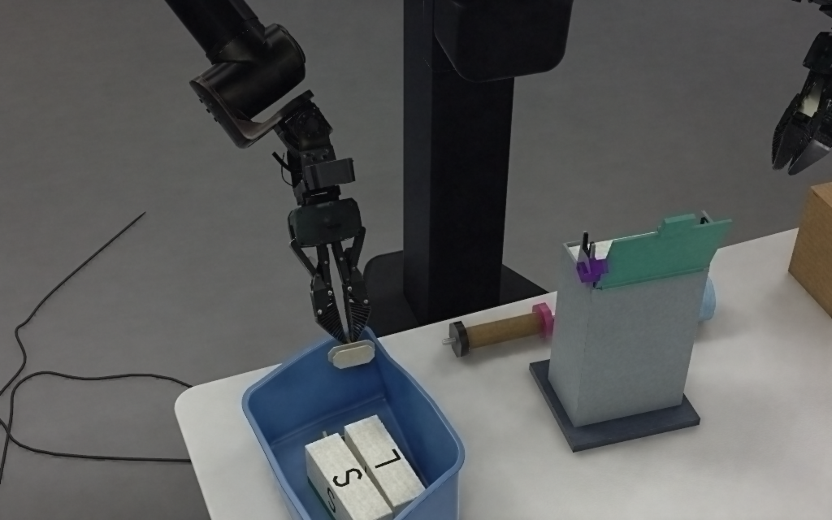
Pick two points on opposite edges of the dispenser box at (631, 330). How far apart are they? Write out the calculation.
Real span ≈ 17.6 cm
Edges: (554, 318), (694, 340)
Span in pixels = √((694 − 554)² + (340 − 318)²) = 142 px
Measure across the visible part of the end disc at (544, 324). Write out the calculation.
Real span ≈ 4.8 cm
Edges: (539, 303), (548, 337)
Span in pixels = √((548 − 539)² + (337 − 303)²) = 35 px
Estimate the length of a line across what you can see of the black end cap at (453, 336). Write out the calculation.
Real span ≈ 4.8 cm
Edges: (451, 323), (458, 357)
Span in pixels = √((458 − 451)² + (357 − 323)²) = 35 px
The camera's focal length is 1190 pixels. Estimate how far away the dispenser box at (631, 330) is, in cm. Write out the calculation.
Depth = focal length × real span ÷ span in pixels = 1190 × 17.6 ÷ 142 = 147.5 cm
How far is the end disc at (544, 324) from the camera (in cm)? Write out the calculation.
Depth = focal length × real span ÷ span in pixels = 1190 × 4.8 ÷ 35 = 163.2 cm
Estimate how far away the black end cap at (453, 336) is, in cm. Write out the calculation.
Depth = focal length × real span ÷ span in pixels = 1190 × 4.8 ÷ 35 = 163.2 cm
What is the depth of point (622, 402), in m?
1.521
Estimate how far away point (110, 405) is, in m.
2.642
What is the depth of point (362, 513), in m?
1.339
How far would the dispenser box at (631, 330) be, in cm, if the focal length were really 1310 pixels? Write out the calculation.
Depth = focal length × real span ÷ span in pixels = 1310 × 17.6 ÷ 142 = 162.4 cm
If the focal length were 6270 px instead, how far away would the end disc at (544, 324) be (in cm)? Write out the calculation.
Depth = focal length × real span ÷ span in pixels = 6270 × 4.8 ÷ 35 = 859.9 cm
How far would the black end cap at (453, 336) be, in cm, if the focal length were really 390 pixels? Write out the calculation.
Depth = focal length × real span ÷ span in pixels = 390 × 4.8 ÷ 35 = 53.5 cm
